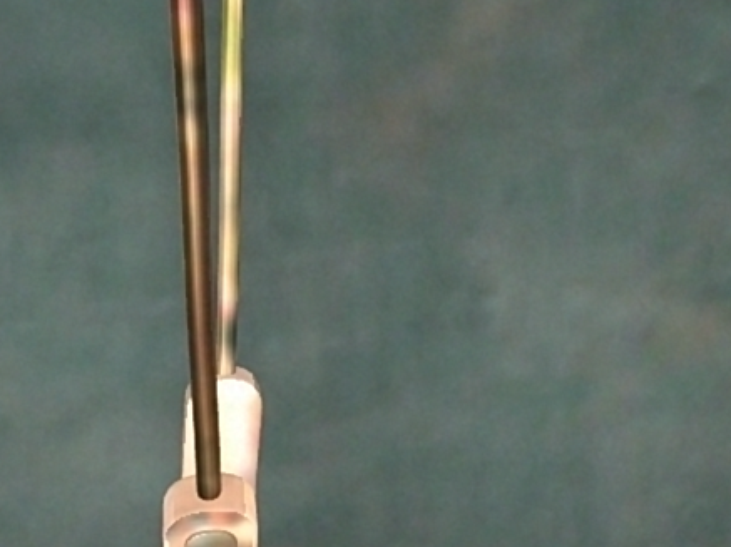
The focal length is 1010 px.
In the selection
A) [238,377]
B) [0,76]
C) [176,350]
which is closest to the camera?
[238,377]

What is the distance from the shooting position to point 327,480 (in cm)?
22.2

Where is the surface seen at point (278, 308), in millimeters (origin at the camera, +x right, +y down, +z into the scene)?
(-18, 7, 209)

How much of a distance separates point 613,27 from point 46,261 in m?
0.12

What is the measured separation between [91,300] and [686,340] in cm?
12.7

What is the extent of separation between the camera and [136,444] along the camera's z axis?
21.3 centimetres

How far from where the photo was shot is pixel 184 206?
10.5cm

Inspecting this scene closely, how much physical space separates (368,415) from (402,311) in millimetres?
24

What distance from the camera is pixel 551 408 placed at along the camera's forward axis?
0.23 metres

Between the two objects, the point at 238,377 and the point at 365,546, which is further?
the point at 365,546

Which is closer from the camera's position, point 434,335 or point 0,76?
point 0,76

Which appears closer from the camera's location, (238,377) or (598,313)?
(238,377)

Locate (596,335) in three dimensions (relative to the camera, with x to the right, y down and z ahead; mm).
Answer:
(49, 13, 222)

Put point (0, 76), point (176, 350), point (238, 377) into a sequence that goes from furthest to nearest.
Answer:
1. point (176, 350)
2. point (0, 76)
3. point (238, 377)

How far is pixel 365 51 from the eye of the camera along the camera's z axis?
0.20m

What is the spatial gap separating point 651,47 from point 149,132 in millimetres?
101

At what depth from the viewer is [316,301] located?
0.690ft

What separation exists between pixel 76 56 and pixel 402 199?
0.07 metres

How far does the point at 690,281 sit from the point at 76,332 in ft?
0.42

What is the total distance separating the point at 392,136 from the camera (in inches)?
7.99

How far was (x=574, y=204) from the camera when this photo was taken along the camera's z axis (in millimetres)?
213

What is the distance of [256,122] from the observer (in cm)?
19.8

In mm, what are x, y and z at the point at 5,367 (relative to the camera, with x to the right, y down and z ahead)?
(-75, 20, 204)
